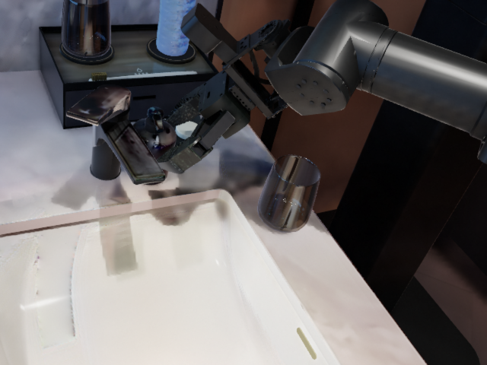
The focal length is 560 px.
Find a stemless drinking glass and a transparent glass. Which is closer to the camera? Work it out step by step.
Stemless drinking glass: pixel (281, 198), depth ≈ 77.8 cm
Transparent glass: pixel (88, 36), depth ≈ 88.8 cm
Comparison: 77.8 < 88.8
Closer to the camera: stemless drinking glass
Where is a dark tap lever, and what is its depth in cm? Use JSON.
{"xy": [95, 112], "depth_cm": 65.8}
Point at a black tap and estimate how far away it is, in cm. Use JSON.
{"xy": [114, 148], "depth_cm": 69.0}
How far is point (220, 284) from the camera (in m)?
0.86
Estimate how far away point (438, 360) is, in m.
1.29
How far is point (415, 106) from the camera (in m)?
0.62
